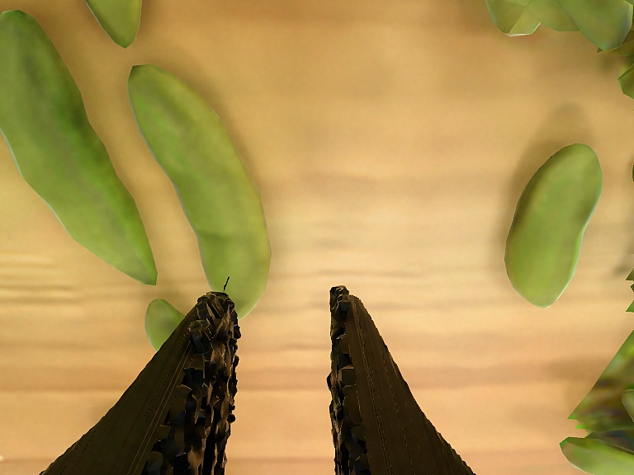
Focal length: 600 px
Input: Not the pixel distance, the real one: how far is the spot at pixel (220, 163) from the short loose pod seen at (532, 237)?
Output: 6cm
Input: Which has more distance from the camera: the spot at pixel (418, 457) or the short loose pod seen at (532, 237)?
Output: The short loose pod seen at (532, 237)
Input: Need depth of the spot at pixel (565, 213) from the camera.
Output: 11cm
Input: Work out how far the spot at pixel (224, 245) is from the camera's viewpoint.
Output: 11cm
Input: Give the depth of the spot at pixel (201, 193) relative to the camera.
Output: 10cm
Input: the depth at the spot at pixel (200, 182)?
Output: 10cm
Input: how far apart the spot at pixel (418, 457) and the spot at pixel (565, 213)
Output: 6cm
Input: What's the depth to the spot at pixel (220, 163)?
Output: 10cm
